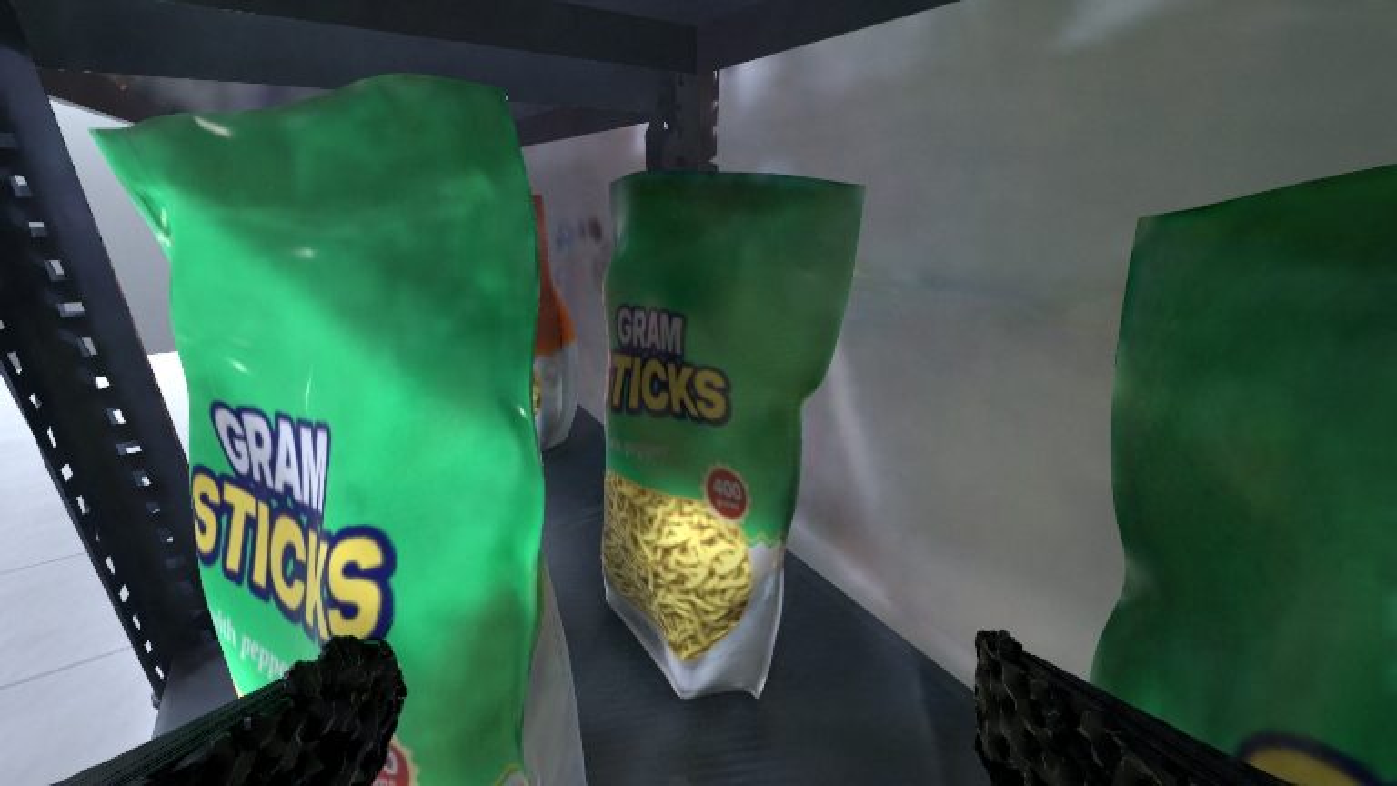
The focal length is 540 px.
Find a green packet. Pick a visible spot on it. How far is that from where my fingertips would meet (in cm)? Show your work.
Where the fingertips would meet: pixel (681, 669), depth: about 8.7 cm
Green packet: pixel (735, 381), depth: about 23.7 cm
Forward = object depth - fingertip depth = 23.7 - 8.7 = 15.0 cm
Right of the fingertips: about 1.9 cm
Down from the fingertips: about -5.0 cm
Straight-line distance = sqrt(forward^2 + right^2 + down^2) = sqrt(15.0^2 + 1.9^2 + (-5.0)^2) = 15.9 cm
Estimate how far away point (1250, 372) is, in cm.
10.1
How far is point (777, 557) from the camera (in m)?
0.265
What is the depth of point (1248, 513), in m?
0.099
